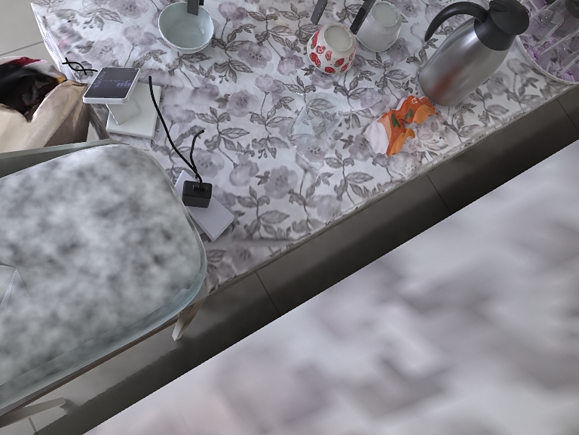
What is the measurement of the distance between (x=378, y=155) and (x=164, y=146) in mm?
467

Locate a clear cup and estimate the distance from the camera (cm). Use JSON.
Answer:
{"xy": [316, 132], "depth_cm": 104.0}

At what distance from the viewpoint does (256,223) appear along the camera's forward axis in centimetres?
105.0

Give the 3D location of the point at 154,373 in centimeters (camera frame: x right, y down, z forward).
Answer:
(-42.1, 48.7, 161.4)

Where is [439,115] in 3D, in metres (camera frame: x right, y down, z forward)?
(0.359, -0.244, 1.233)

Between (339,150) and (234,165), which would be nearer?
(234,165)

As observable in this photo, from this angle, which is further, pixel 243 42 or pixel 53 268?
pixel 243 42

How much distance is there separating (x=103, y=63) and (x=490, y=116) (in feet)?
2.96

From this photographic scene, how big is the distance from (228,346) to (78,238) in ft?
4.02

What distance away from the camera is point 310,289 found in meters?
1.81

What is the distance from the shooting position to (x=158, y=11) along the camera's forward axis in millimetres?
1131

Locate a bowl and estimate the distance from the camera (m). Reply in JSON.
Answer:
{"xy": [186, 25], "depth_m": 1.125}

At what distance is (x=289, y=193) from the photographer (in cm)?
108.5

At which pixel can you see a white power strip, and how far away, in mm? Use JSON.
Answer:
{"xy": [209, 220], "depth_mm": 999}

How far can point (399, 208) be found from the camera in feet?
6.50

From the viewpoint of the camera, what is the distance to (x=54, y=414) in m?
1.52

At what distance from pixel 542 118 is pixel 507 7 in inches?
56.88

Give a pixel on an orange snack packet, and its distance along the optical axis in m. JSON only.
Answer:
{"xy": [383, 132], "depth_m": 1.155}

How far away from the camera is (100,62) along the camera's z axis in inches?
41.97

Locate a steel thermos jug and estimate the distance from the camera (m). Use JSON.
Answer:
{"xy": [447, 78], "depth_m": 1.148}

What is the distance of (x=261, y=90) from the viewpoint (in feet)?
3.73
